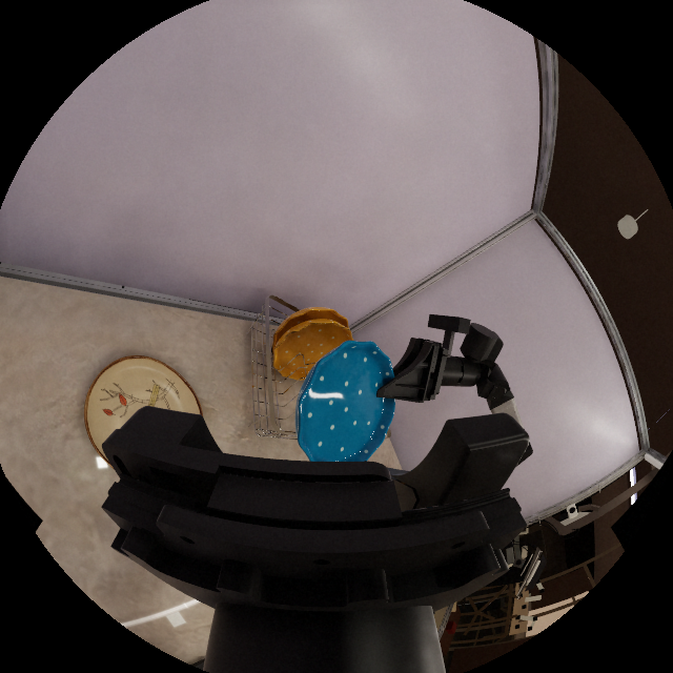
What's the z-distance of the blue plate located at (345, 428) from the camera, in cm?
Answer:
I'd say 34.1 cm.
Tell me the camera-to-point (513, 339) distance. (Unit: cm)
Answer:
About 73.1 cm from the camera.
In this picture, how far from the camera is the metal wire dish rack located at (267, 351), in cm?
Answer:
Its depth is about 44.7 cm.
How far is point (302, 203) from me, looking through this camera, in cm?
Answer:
42.3 cm from the camera.
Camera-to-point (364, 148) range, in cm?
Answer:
Somewhere near 34.7 cm.
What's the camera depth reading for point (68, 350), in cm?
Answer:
I'd say 21.8 cm.
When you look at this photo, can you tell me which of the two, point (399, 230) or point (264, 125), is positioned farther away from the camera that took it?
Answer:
Point (399, 230) sits farther back.
